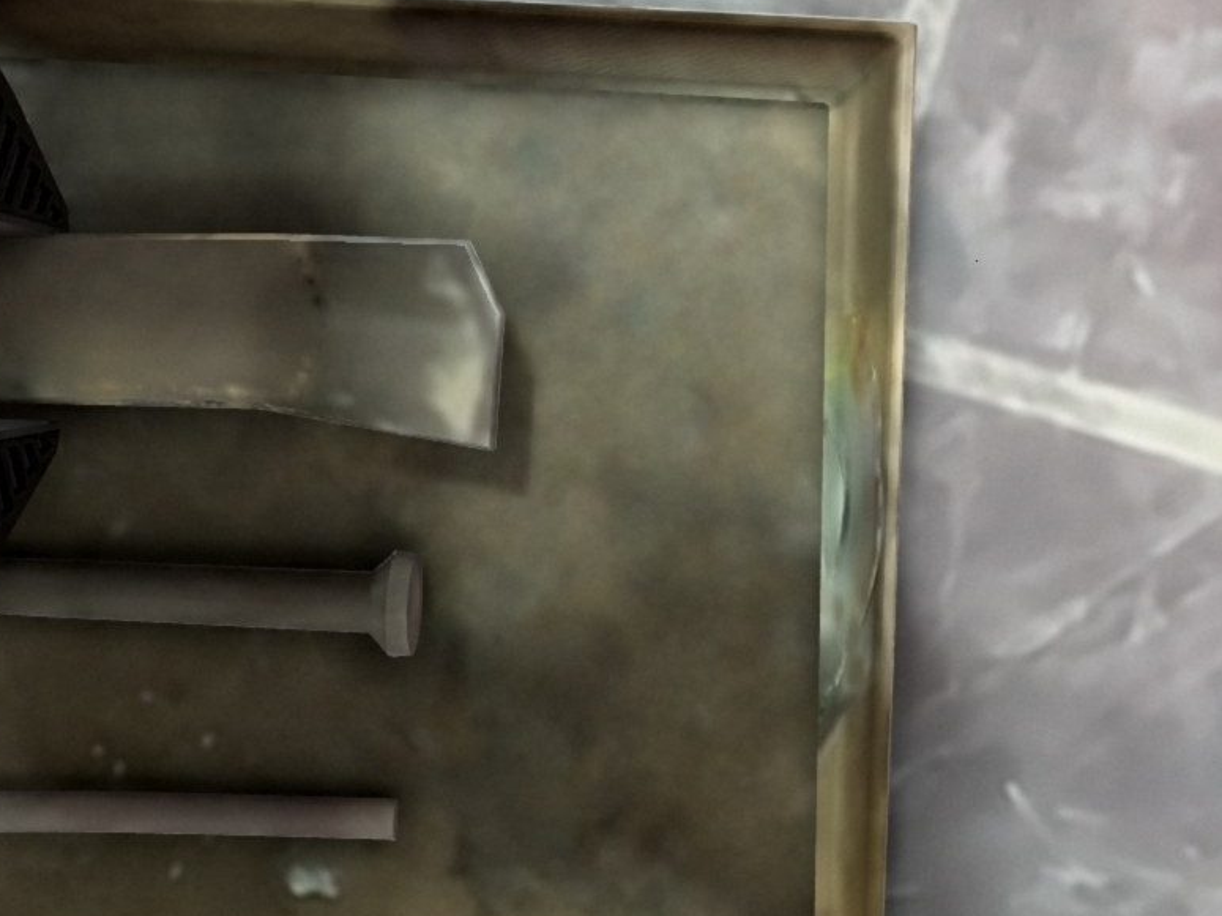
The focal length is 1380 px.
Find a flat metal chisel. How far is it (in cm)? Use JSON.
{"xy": [166, 301], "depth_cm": 19.5}
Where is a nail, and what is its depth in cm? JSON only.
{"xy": [347, 593], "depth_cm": 20.9}
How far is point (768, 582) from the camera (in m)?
0.218
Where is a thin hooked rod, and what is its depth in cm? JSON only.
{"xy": [175, 809], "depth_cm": 21.4}
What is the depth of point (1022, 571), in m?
0.222
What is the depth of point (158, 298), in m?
0.195
